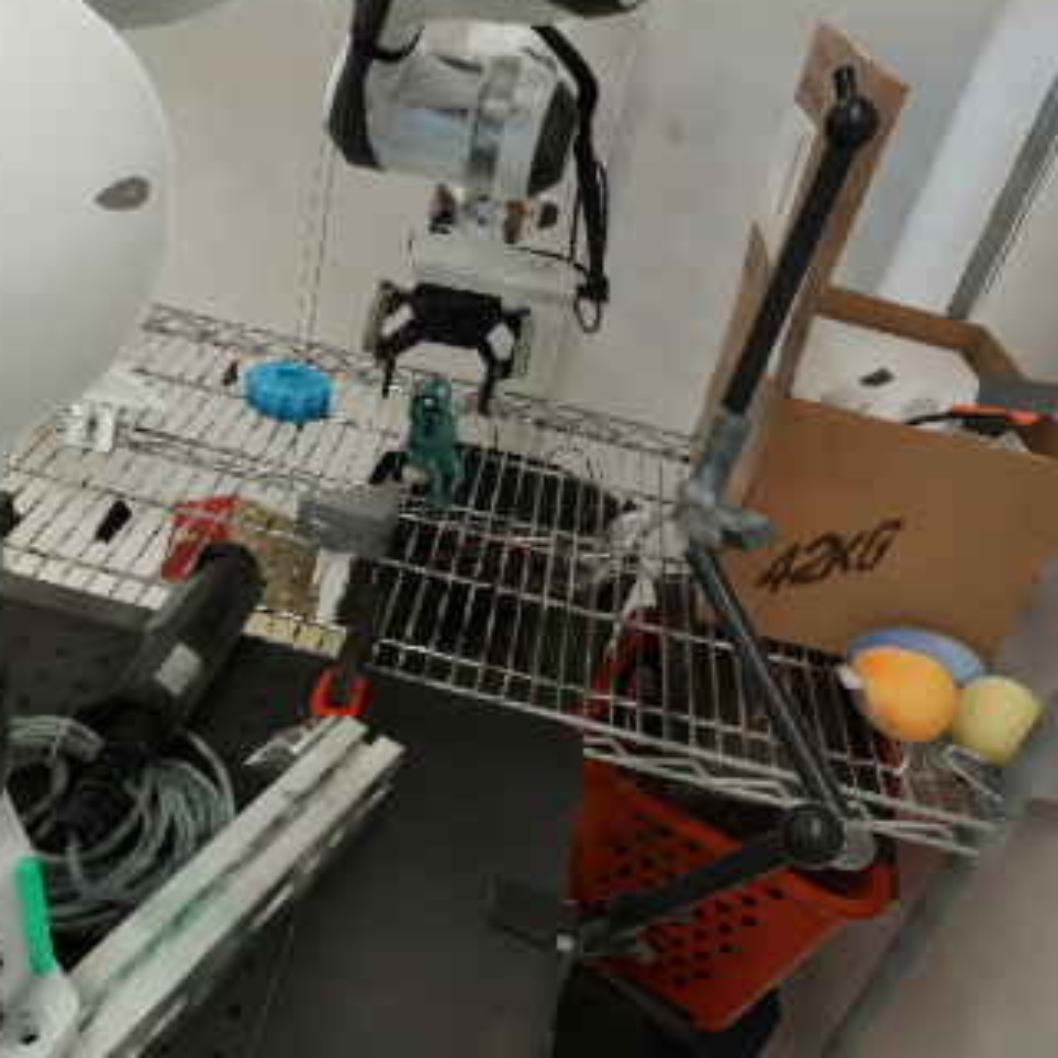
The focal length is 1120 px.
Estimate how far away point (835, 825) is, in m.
0.491
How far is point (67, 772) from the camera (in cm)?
60.5
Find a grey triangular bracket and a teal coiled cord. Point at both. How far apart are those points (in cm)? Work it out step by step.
Grey triangular bracket: pixel (367, 532), depth ~ 92.0 cm
Teal coiled cord: pixel (446, 410), depth ~ 107.9 cm
Offset across the image ~ 13.9 cm
Depth offset = 107.9 - 92.0 = 15.9 cm
Straight-line distance = sqrt(offset across the image**2 + depth offset**2) = sqrt(13.9**2 + 15.9**2) = 21.1 cm
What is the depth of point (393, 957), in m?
0.573
